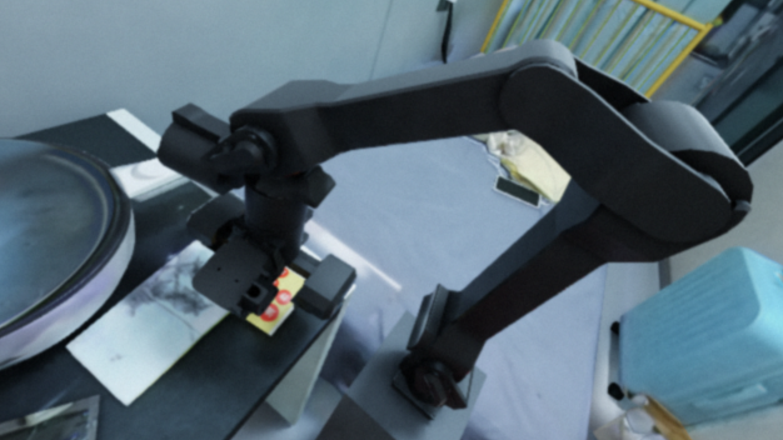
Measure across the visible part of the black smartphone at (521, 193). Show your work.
Actual size ≈ 17.4 cm
Endpoints: (494, 182), (540, 201)
Apparent size = √((540 - 494)² + (201 - 182)²) = 50 px
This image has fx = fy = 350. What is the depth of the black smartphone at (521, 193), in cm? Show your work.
Distance from the camera = focal length × actual size / apparent size = 350 × 17.4 / 50 = 121.8 cm
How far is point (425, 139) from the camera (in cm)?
21.1
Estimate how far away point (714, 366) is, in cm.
104.0
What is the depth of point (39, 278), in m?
0.29
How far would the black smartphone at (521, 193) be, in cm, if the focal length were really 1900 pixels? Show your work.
Distance from the camera = focal length × actual size / apparent size = 1900 × 17.4 / 50 = 661.2 cm
